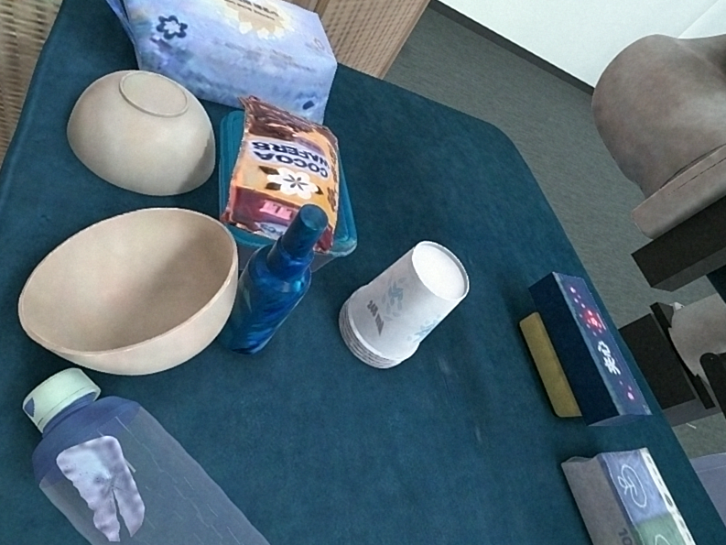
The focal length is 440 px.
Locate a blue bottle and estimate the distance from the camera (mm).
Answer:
[253, 316], 274 mm

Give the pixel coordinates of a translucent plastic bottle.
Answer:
(77, 455)

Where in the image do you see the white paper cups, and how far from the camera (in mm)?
(389, 333), 348 mm

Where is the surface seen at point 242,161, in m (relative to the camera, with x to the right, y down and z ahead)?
(-0.091, -0.083, 0.326)

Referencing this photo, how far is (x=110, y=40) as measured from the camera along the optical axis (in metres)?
0.440

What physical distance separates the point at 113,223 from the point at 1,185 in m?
0.096

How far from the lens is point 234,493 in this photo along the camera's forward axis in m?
0.275

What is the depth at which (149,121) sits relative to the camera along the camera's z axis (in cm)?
33.8

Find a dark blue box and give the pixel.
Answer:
(601, 360)

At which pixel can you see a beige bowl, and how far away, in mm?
(165, 292), 311 mm

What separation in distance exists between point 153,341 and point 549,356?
39.6 cm

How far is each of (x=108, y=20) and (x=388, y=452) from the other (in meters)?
0.510

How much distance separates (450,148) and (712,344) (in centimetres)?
47.3

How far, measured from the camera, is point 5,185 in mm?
309

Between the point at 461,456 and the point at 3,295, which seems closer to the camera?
the point at 3,295

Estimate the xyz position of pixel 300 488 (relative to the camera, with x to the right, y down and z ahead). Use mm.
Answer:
(-42, 145, 295)

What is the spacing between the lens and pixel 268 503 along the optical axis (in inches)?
11.06

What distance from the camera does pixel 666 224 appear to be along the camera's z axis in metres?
0.260

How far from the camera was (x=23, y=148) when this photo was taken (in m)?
0.331

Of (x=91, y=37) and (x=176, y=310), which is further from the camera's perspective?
(x=91, y=37)

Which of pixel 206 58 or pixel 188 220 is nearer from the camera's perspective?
pixel 188 220

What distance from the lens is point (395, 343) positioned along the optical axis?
1.164 ft

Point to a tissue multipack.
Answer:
(619, 481)
